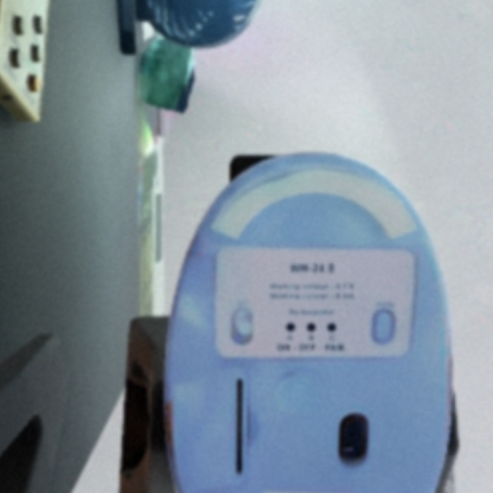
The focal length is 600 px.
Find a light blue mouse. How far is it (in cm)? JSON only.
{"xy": [336, 398], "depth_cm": 12.5}
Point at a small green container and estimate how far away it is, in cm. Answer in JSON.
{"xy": [174, 64], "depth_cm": 61.0}
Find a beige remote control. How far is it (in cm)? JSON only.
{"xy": [6, 50], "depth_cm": 24.9}
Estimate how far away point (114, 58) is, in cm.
50.3
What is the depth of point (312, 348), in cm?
12.3
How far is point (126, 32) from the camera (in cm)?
51.3
